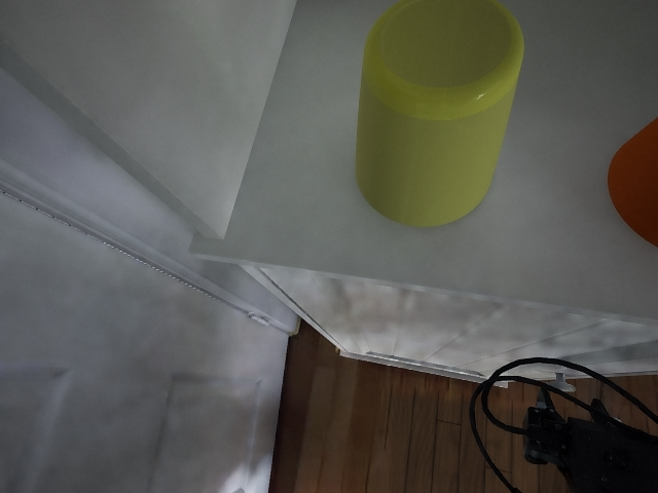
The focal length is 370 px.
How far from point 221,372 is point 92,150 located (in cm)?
42.3

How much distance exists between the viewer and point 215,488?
0.630 m

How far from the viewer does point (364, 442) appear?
2.960 ft

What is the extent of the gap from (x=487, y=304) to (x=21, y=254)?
13.83 inches

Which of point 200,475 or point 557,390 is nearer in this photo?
point 557,390

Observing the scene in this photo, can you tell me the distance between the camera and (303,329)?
1024mm

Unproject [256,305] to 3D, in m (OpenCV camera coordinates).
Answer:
(-0.143, 0.116, 0.730)

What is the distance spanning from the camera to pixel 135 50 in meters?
0.132

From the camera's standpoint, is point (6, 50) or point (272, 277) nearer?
point (6, 50)

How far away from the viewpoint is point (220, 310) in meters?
0.610

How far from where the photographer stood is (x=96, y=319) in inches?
13.98

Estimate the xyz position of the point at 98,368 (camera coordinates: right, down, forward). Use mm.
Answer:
(-224, 118, 360)

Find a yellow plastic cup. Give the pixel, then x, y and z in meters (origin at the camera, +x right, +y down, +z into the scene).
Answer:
[424, 66], at (0.034, -0.064, 0.131)

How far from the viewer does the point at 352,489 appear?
2.853 ft

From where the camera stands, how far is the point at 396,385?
940 millimetres

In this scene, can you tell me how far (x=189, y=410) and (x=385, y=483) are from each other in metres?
0.564

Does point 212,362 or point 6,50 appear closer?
point 6,50

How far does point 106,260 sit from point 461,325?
35.3cm
